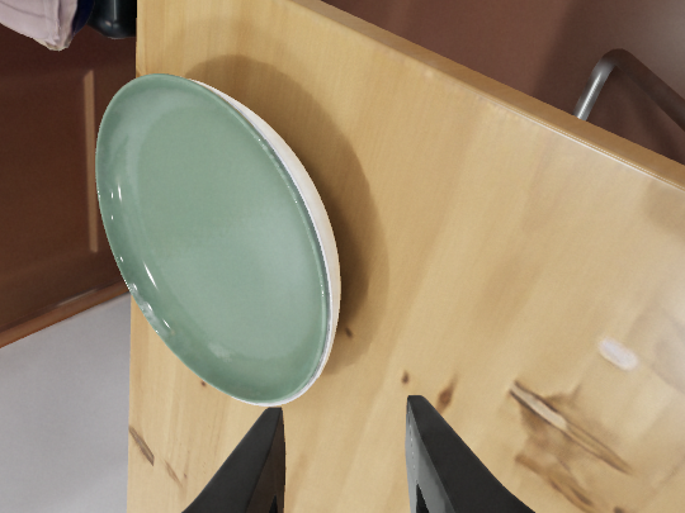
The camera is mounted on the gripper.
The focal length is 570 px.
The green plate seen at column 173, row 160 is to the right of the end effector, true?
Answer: No
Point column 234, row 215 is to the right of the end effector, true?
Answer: No
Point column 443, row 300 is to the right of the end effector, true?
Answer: Yes
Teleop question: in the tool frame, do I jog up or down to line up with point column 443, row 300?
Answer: Down
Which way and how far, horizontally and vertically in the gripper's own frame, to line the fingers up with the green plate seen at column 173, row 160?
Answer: Left by 9.0 centimetres, then down by 1.6 centimetres
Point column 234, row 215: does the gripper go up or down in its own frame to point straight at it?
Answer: Down
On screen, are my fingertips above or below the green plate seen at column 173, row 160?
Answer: Below
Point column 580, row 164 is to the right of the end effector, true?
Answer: Yes
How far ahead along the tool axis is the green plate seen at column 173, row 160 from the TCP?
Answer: 21.2 centimetres
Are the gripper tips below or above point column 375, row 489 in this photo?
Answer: Above
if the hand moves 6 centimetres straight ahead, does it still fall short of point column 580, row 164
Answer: Yes
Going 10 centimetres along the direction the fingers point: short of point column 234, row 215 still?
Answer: Yes
